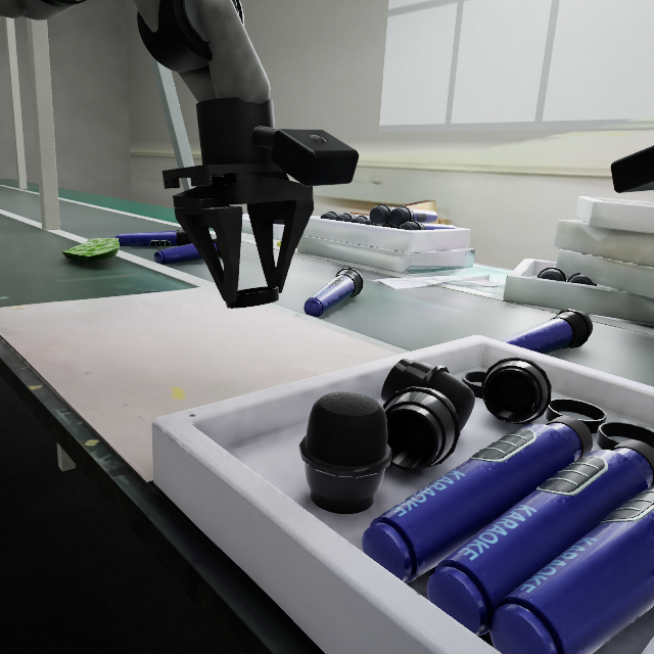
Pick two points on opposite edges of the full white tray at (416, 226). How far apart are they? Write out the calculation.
Real span ≈ 36.8 cm
Opposite edges: (321, 215), (469, 239)
Apparent span = √((469 - 321)² + (239 - 215)²) = 150 px
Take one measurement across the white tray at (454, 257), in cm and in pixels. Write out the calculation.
Real span ≈ 43.9 cm
Opposite edges: (297, 249), (473, 263)
Apparent span = √((473 - 297)² + (263 - 249)²) = 177 px
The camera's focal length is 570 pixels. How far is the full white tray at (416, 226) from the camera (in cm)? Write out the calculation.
Depth = focal length × real span / apparent span = 570 × 36.8 / 150 = 139.8 cm
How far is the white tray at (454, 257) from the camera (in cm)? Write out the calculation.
Depth = focal length × real span / apparent span = 570 × 43.9 / 177 = 141.4 cm
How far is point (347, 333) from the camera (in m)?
0.74
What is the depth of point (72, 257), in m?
1.12
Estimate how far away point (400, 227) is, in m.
1.31
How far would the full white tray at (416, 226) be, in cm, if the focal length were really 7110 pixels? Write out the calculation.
Depth = focal length × real span / apparent span = 7110 × 36.8 / 150 = 1744.3 cm
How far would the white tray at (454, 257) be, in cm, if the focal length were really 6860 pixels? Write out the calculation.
Depth = focal length × real span / apparent span = 6860 × 43.9 / 177 = 1701.4 cm
